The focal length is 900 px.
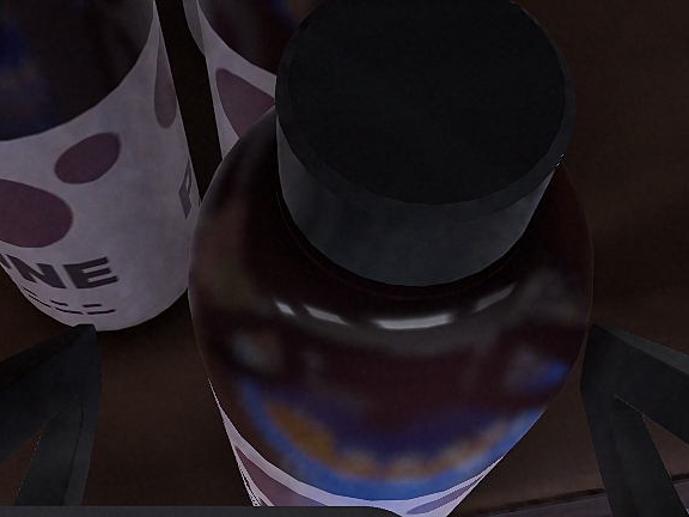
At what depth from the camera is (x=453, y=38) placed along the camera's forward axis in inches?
3.95

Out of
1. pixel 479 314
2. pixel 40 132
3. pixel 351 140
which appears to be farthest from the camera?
pixel 40 132

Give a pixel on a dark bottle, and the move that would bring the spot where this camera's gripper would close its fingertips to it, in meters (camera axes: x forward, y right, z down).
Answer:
[432, 122], offset (-0.069, 0.010, -0.032)

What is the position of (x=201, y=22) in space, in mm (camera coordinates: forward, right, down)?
(200, -32, -53)

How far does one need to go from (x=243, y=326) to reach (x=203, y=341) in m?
0.015

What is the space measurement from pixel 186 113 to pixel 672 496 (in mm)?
229

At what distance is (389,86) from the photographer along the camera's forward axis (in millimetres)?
97

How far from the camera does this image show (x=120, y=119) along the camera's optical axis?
192 mm

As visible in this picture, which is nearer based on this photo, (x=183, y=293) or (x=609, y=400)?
(x=609, y=400)

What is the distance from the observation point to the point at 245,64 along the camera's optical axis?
0.189 metres

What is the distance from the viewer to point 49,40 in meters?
0.160

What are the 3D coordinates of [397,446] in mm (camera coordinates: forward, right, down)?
(124, 7, 26)

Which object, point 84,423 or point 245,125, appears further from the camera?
point 245,125

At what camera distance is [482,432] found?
12.6 centimetres

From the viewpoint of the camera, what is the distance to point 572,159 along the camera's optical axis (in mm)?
323

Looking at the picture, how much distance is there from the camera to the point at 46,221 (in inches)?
8.29

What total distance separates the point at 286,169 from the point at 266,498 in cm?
11.8

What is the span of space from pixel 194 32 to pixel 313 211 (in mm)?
237
